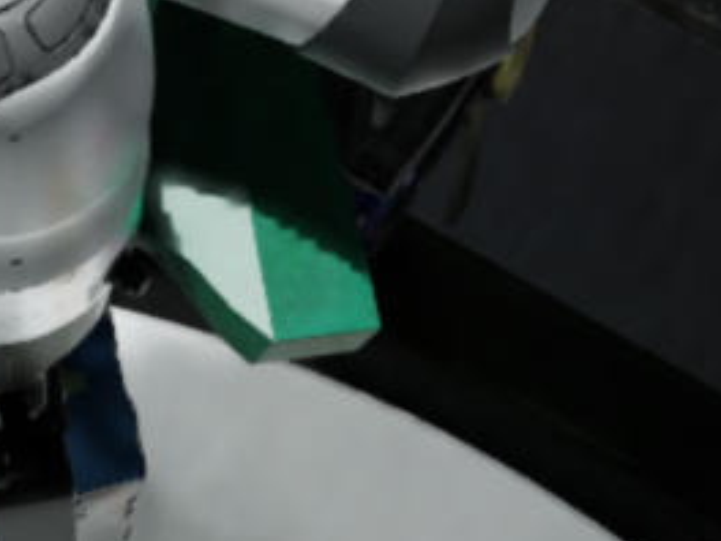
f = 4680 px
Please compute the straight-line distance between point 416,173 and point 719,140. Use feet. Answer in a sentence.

The distance separating point 416,173 and point 719,140 is roughly 2.8 ft.

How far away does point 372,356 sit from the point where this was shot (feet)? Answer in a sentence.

Along the camera's viewing axis, point 372,356 is 8.0 ft out.

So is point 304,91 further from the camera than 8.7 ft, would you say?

nope

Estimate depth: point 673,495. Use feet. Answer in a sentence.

From the viewpoint of this photo, point 673,495 is 7.6 ft away.

